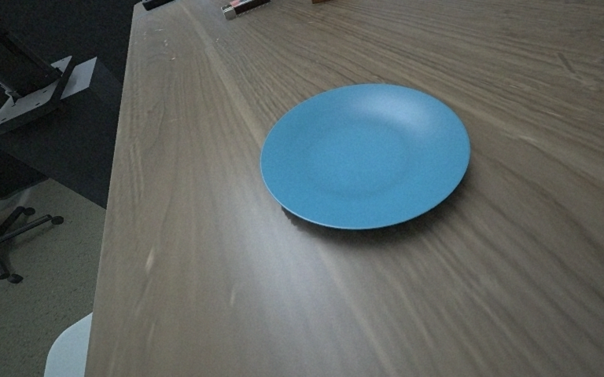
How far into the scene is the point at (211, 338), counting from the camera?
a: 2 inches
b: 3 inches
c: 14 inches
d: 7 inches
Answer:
b
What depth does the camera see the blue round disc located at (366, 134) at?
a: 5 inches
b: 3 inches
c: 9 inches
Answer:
a
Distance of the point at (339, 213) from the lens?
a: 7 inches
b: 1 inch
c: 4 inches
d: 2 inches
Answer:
c
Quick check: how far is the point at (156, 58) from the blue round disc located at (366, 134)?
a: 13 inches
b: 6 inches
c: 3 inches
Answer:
a
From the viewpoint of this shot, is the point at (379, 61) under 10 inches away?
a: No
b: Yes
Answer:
b
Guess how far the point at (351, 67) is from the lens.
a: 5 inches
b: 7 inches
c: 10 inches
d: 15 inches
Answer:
b
